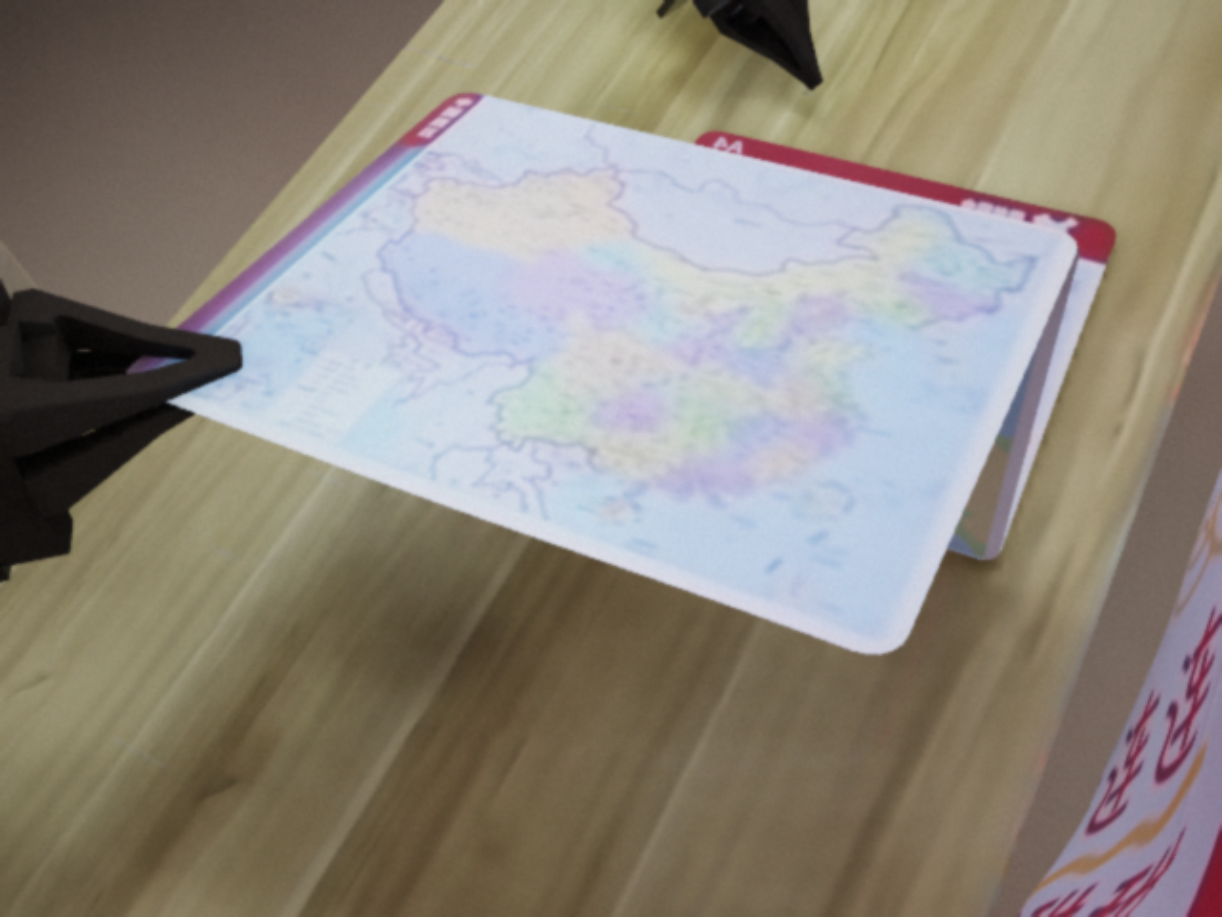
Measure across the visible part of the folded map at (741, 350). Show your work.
True span ≈ 33.5 cm
Opposite edges: (322, 202), (1034, 455)
Span in pixels = √((1034 − 322)² + (455 − 202)²) = 756 px
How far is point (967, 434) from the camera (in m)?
0.397
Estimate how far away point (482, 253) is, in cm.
47.7
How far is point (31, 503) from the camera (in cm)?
42.0
